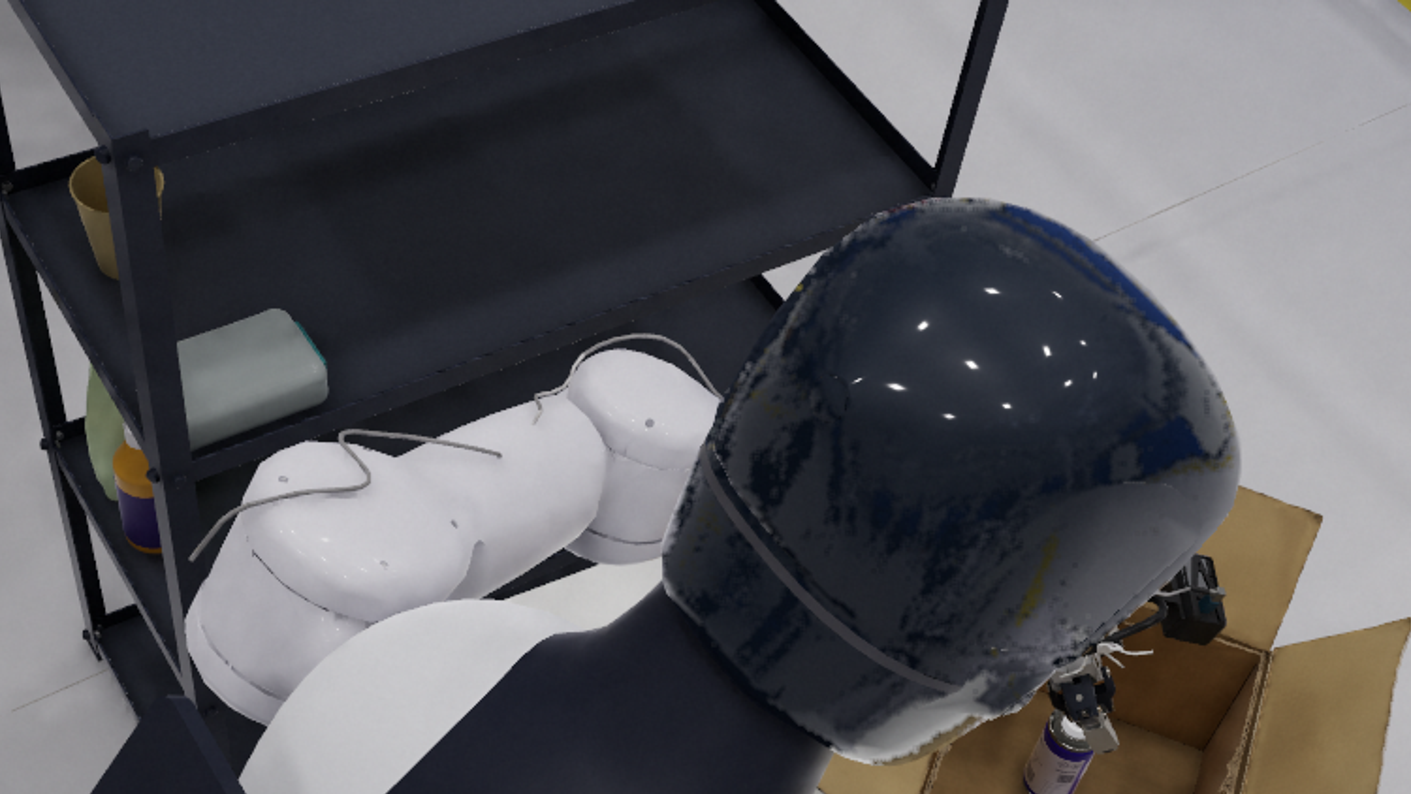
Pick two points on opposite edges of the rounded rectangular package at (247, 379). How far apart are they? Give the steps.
True size ≈ 9.0 cm
Edge pixels: (229, 325), (264, 425)
Size in the image = √((264 - 229)² + (425 - 325)²) = 106 px
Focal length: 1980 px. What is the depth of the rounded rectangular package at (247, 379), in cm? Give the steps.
Depth = focal length · true size / size in the image = 1980 · 9.0 / 106 = 168.1 cm
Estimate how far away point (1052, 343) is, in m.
0.674
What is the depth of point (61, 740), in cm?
225.8
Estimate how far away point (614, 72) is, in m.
2.009
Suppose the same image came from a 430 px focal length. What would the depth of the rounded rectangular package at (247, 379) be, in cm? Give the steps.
Depth = focal length · true size / size in the image = 430 · 9.0 / 106 = 36.5 cm
